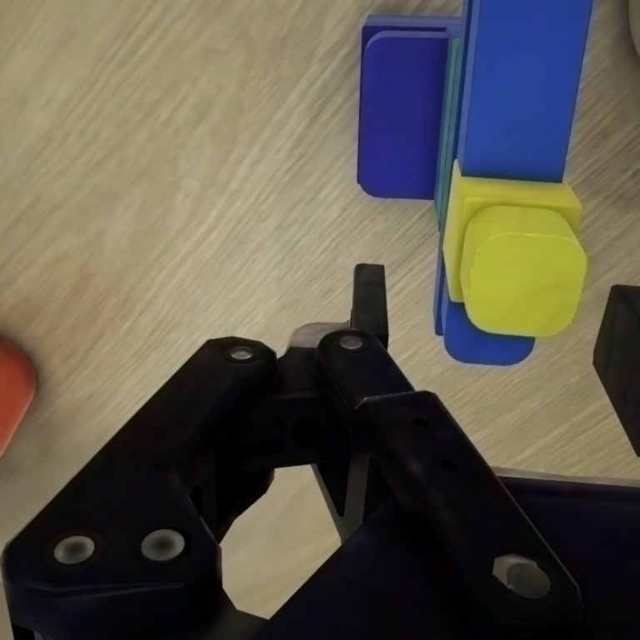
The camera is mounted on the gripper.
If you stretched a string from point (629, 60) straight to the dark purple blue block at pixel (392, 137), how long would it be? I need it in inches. 5.1 in
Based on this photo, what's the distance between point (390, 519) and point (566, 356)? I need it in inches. 13.1 in
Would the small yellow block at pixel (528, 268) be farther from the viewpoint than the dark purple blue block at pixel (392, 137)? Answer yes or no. no
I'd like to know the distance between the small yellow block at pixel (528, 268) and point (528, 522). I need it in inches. 4.1 in
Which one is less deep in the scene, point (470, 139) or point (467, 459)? point (467, 459)
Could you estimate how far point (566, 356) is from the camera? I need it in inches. 15.8 in
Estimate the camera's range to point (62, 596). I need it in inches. 3.1 in
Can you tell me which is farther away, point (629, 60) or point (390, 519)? point (629, 60)
